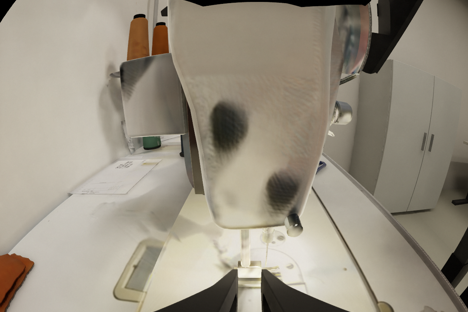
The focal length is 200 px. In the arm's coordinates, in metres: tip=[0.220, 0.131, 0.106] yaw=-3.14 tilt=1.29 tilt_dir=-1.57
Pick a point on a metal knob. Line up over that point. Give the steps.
Metal knob: pixel (344, 119)
Going straight down, the gripper lands at: (249, 309)
Offset right in the picture: about 0.064 m
Offset up in the picture: about 0.058 m
Picture right, in the arm's axes = (cos(yaw), sin(yaw)) = (cos(-3.14), sin(-3.14)) = (-1.000, -0.002)
Picture up, in the arm's axes = (-sin(yaw), cos(yaw)) = (0.002, -1.000)
Move = offset right * picture right + offset up * picture up = 0.064 * (-1.000, -0.002) + 0.058 * (0.002, -1.000) = (-0.064, -0.058) m
Goal = tip + move = (0.220, 0.131) + (-0.064, -0.058) = (0.156, 0.073) m
Length of the move = sqrt((-0.064)^2 + (-0.058)^2) = 0.086 m
Lined up to begin with (within 0.02 m)? 0.086 >= 0.02, so no
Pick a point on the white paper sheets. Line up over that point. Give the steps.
White paper sheets: pixel (119, 169)
Going straight down, the gripper lands at: (249, 309)
Offset right in the picture: about -0.265 m
Offset up in the picture: about 0.261 m
Picture right, in the arm's axes = (cos(yaw), sin(yaw)) = (cos(-3.14), sin(-3.14)) = (-1.000, -0.002)
Picture up, in the arm's axes = (-sin(yaw), cos(yaw)) = (0.002, -1.000)
Move = offset right * picture right + offset up * picture up = -0.265 * (-1.000, -0.002) + 0.261 * (0.002, -1.000) = (0.266, -0.260) m
Goal = tip + move = (0.220, 0.131) + (0.266, -0.260) = (0.486, -0.129) m
Length of the move = sqrt(0.266^2 + (-0.260)^2) = 0.372 m
Lined up to begin with (within 0.02 m)? 0.372 >= 0.02, so no
